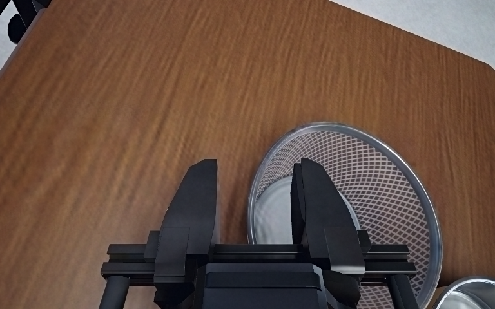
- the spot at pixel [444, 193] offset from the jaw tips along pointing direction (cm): 6.8
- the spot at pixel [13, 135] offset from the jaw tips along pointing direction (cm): 4.8
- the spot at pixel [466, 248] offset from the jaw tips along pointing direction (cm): 3.0
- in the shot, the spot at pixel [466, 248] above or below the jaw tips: below
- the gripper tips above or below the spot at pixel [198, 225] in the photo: above
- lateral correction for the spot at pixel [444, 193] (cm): 15.6 right
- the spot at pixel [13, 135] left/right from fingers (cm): 14.2 left
